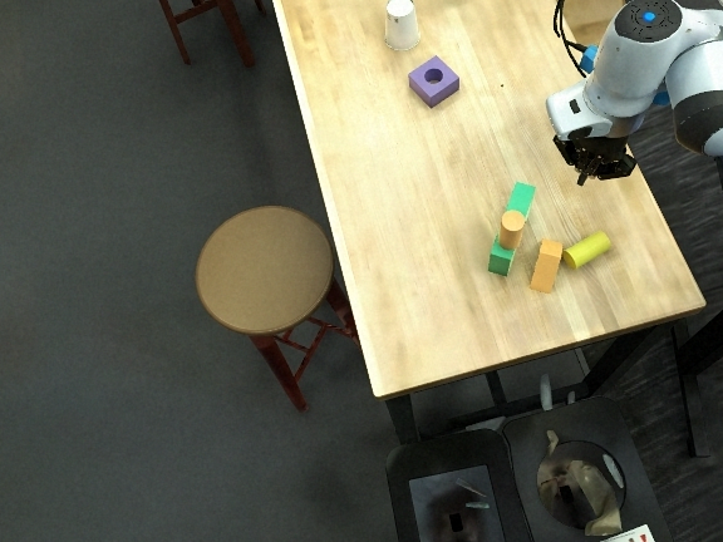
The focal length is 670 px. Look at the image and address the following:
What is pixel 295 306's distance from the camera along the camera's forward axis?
154.9cm

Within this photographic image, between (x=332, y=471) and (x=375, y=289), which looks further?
(x=332, y=471)

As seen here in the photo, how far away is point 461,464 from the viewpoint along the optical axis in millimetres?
1523

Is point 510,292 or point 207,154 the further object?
point 207,154

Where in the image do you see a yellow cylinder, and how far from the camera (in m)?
(571,259), 1.167 m

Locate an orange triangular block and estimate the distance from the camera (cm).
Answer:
(547, 277), 116.8 cm

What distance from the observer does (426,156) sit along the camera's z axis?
1320 millimetres

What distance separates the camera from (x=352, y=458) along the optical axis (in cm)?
207.2

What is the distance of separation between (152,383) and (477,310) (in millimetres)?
1430

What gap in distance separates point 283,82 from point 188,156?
48.2 cm

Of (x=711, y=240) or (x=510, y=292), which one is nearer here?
(x=510, y=292)

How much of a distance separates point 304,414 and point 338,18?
1223 millimetres

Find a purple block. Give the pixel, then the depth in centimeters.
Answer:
[446, 85], 133.5 centimeters

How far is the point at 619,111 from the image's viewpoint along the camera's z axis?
843 mm

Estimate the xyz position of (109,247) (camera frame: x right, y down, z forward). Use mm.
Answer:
(-922, -85, 2481)

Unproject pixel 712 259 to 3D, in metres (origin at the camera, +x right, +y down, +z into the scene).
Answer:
(1.168, -0.040, 2.192)

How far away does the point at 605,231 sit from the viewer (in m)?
1.21

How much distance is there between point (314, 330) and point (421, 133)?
3.505 ft

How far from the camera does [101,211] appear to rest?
2.55 meters

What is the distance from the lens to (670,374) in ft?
6.75
